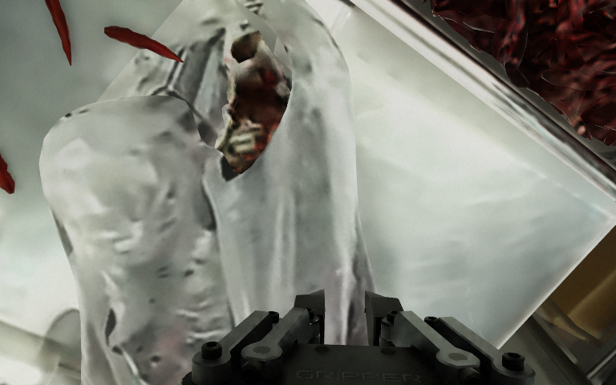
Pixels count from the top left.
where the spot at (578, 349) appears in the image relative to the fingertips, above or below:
below
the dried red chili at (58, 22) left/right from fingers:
21.2 cm left
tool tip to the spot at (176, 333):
15.1 cm
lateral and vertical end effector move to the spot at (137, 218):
14.2 cm left, 2.6 cm up
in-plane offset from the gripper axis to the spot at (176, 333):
11.6 cm left, 5.6 cm down
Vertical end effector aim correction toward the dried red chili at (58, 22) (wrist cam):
up
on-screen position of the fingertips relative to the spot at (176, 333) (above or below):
above
